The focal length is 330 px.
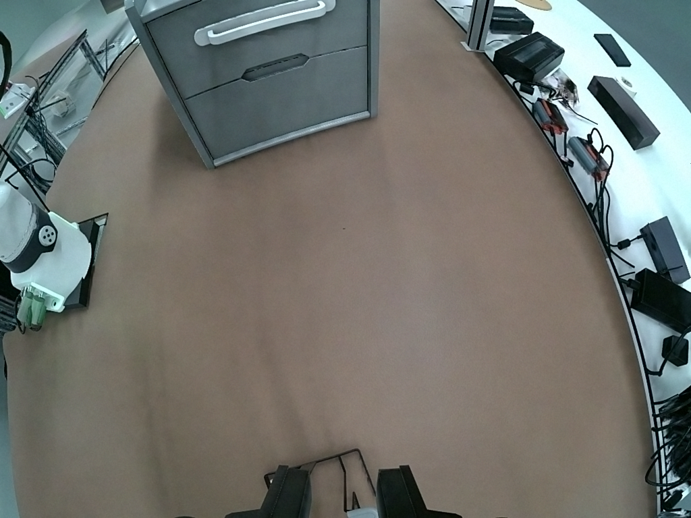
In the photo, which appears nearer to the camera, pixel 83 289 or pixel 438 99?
pixel 83 289

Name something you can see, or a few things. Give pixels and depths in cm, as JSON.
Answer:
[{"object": "cup holder", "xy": [370, 510], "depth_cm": 21.9}, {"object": "long dark box", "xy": [631, 129], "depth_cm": 58.0}]

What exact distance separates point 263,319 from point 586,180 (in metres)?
0.675

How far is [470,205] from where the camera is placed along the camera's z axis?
523mm

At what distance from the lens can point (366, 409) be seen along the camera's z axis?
1.319ft

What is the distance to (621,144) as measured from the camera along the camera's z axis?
0.601 meters

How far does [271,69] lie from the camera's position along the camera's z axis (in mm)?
469

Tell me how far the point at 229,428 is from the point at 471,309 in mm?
378

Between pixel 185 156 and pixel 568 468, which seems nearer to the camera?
pixel 568 468

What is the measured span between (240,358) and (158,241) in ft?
0.876

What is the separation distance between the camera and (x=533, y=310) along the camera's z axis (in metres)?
0.442

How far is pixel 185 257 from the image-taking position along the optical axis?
50.8 cm

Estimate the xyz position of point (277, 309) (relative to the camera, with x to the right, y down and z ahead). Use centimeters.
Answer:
(-9.8, 7.3, 46.5)

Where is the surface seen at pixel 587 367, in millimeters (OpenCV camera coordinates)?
(371, 167, 397)

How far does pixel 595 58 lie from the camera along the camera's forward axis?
78.0 centimetres

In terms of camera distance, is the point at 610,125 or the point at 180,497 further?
the point at 610,125

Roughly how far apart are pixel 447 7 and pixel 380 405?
1.206 metres

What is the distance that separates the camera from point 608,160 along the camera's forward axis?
57.8 centimetres
